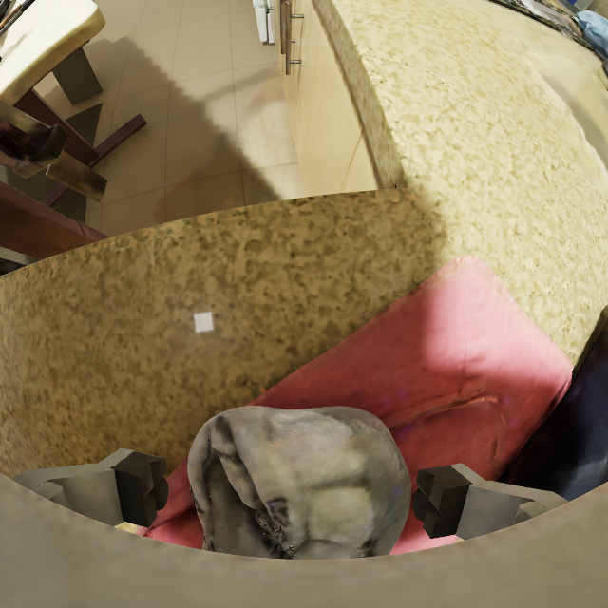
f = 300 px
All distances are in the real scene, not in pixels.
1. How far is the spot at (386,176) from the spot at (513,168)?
~9.2 cm
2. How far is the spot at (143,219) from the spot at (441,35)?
~111.8 cm
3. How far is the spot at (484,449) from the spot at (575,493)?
~8.7 cm
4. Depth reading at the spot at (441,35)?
~16.7 cm
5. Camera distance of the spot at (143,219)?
~101.0 cm
